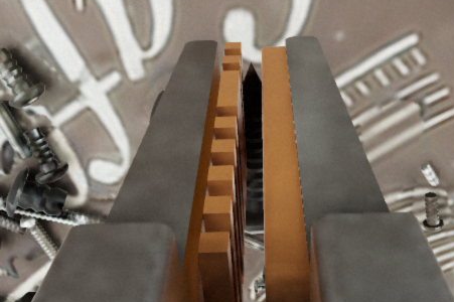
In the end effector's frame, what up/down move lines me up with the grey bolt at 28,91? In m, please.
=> down: 0.024
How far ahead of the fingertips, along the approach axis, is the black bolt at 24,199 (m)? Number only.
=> 0.045
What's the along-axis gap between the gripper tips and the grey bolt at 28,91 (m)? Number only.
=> 0.047
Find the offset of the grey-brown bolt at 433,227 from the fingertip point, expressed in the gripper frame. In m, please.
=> right: 0.043, down: 0.057, forward: 0.038
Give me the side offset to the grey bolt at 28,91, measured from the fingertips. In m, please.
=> left: 0.051
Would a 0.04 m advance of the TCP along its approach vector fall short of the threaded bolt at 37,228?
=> yes
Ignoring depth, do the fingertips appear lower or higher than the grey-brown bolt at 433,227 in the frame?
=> higher
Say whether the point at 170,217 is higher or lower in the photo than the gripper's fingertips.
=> lower
